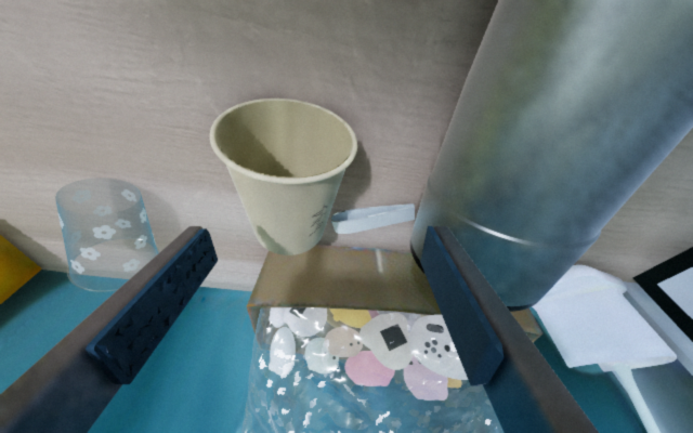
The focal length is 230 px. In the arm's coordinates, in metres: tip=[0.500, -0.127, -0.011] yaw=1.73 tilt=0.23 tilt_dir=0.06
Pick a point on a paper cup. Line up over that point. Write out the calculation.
Paper cup: pixel (305, 148)
Spot straight below the gripper: (325, 199)
Offset right in the picture ≈ -0.019 m
Offset up in the picture ≈ 0.003 m
Picture right, in the arm's axes = (cos(yaw), sin(yaw)) = (cos(1.73), sin(1.73)) = (-0.159, 0.987)
Picture up, in the arm's axes = (-sin(yaw), cos(yaw)) = (-0.987, -0.159)
Move = offset right · picture right + offset up · picture up = -0.019 · (-0.159, 0.987) + 0.003 · (-0.987, -0.159) = (0.000, -0.019) m
Target = tip + move = (0.500, -0.127) + (0.000, -0.019) = (0.500, -0.146) m
Length of the move = √(0.000² + (-0.019)²) = 0.019 m
Lined up to begin with (within 0.02 m)? 0.019 < 0.02, so yes
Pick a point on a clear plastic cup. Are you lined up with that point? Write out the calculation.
Clear plastic cup: pixel (120, 225)
Spot straight below the gripper: (325, 199)
Offset right in the picture ≈ -0.157 m
Offset up in the picture ≈ -0.044 m
Picture right, in the arm's axes = (cos(yaw), sin(yaw)) = (cos(1.73), sin(1.73)) = (-0.159, 0.987)
Picture up, in the arm's axes = (-sin(yaw), cos(yaw)) = (-0.987, -0.159)
Move = offset right · picture right + offset up · picture up = -0.157 · (-0.159, 0.987) + (-0.044) · (-0.987, -0.159) = (0.068, -0.148) m
Target = tip + move = (0.500, -0.127) + (0.068, -0.148) = (0.568, -0.275) m
Length of the move = √(0.068² + (-0.148)²) = 0.163 m
Lined up (within 0.02 m)? 0.163 ≥ 0.02, so no
